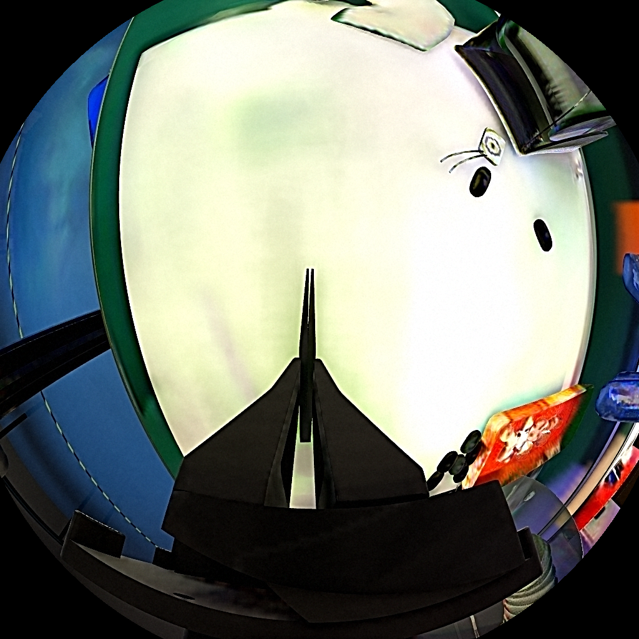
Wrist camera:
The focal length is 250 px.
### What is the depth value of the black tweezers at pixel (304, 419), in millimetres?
About 120mm.

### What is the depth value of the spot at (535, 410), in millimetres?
About 118mm.

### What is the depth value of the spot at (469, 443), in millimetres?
About 133mm.

